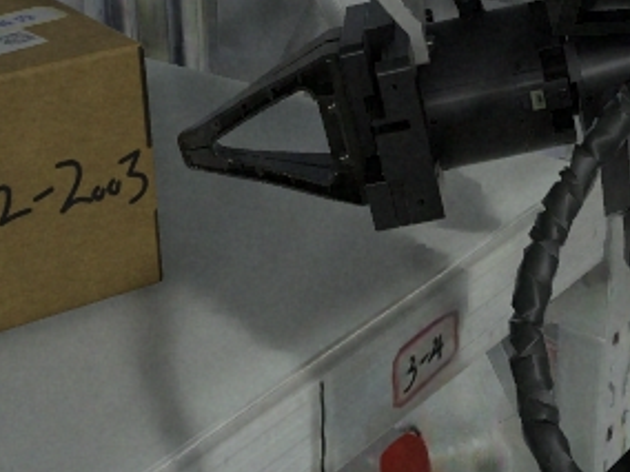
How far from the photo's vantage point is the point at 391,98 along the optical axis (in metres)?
0.519

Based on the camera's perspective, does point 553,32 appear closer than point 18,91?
Yes

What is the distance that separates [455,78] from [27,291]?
190 millimetres

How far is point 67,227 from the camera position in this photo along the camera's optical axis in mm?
586

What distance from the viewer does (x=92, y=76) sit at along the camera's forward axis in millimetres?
568

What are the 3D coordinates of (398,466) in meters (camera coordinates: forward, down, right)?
(1.188, 0.187, 0.067)

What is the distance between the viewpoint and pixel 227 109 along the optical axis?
570mm

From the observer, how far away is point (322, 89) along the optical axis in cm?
55.9

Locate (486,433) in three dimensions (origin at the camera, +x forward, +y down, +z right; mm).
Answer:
(1257, 169, 148)

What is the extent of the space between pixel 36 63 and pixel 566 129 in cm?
20.2

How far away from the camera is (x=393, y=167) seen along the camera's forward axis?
0.529m

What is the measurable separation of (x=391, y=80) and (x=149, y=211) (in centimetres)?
13.8

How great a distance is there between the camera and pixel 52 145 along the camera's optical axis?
0.569m

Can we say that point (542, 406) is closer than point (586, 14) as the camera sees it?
Yes

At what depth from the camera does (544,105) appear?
1.767ft

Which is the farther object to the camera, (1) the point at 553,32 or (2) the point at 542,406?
(1) the point at 553,32

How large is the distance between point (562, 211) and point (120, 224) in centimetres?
26.5
